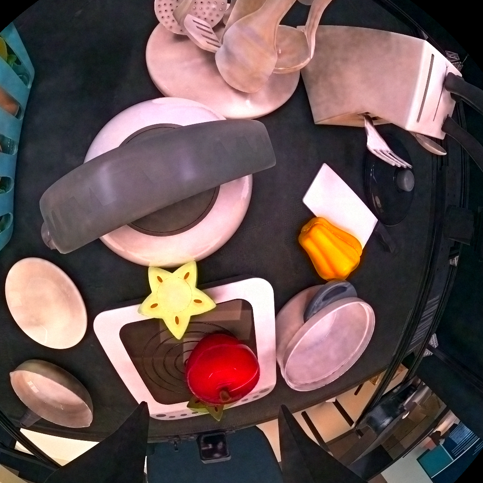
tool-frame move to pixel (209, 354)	left by 0.4 cm / up by 2.1 cm / forward by 3.6 cm
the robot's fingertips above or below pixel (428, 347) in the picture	below
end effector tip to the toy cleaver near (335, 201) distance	21.1 cm
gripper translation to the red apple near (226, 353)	right by 0.8 cm / up by 2.2 cm / forward by 3.6 cm
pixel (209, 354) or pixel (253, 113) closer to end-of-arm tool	pixel (209, 354)
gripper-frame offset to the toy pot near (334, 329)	right by 14.9 cm / down by 1.1 cm / forward by 15.0 cm
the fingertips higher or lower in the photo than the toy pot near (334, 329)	lower
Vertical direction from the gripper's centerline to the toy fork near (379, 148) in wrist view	up
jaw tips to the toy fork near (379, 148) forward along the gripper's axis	2.1 cm
